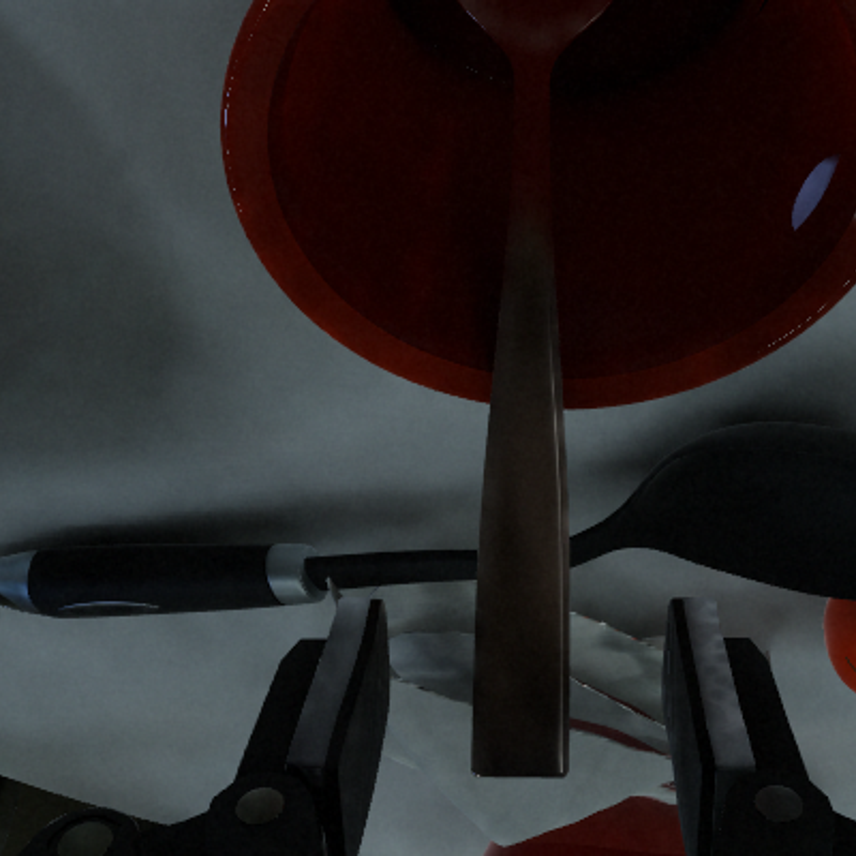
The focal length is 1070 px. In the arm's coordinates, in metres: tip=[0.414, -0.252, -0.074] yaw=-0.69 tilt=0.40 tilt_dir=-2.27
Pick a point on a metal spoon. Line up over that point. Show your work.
Metal spoon: pixel (527, 411)
Going straight down, the gripper lands at: (525, 594)
Offset right in the picture ~ 0.000 m
Offset up in the picture ~ 0.018 m
Picture right, in the arm's axes = (cos(yaw), sin(yaw)) = (cos(-0.69), sin(-0.69)) = (0.771, -0.637)
Picture up, in the arm's axes = (-sin(yaw), cos(yaw)) = (0.637, 0.771)
Move = offset right * picture right + offset up * picture up = 0.000 * (0.771, -0.637) + 0.018 * (0.637, 0.771) = (0.011, 0.014) m
Goal = tip + move = (0.414, -0.252) + (0.011, 0.014) = (0.425, -0.238) m
Length of the move = sqrt(0.011**2 + 0.014**2) = 0.018 m
Lined up to begin with (within 0.02 m)? 0.018 < 0.02, so yes
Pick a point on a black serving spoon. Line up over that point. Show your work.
Black serving spoon: pixel (722, 480)
Going straight down, the gripper lands at: (525, 594)
Offset right in the picture ~ 0.057 m
Offset up in the picture ~ -0.111 m (measured in the arm's xy plane; from this camera angle, the point appears above the landing spot)
Picture right, in the arm's axes = (cos(yaw), sin(yaw)) = (cos(-0.69), sin(-0.69)) = (0.771, -0.637)
Picture up, in the arm's axes = (-sin(yaw), cos(yaw)) = (0.637, 0.771)
Move = offset right * picture right + offset up * picture up = 0.057 * (0.771, -0.637) + (-0.111) * (0.637, 0.771) = (-0.027, -0.122) m
Goal = tip + move = (0.414, -0.252) + (-0.027, -0.122) = (0.387, -0.374) m
Length of the move = sqrt((-0.027)**2 + (-0.122)**2) = 0.125 m
Lined up to begin with (within 0.02 m)? 0.125 >= 0.02, so no
